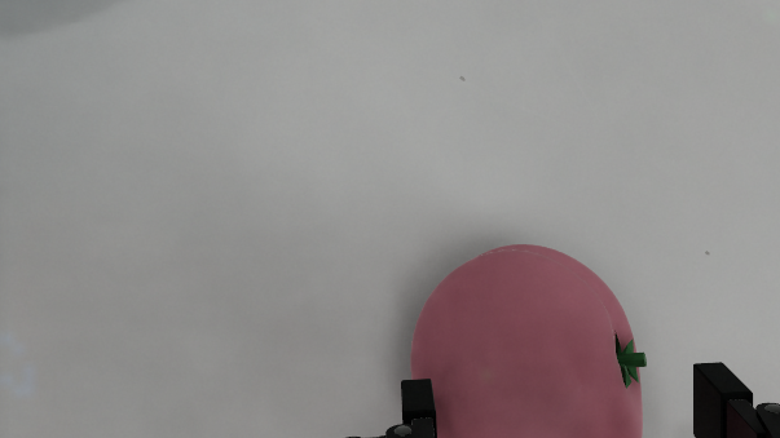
[request] Distance of the spot at pixel column 13, row 433 from the gripper fingertips?
[reply] 0.133 m
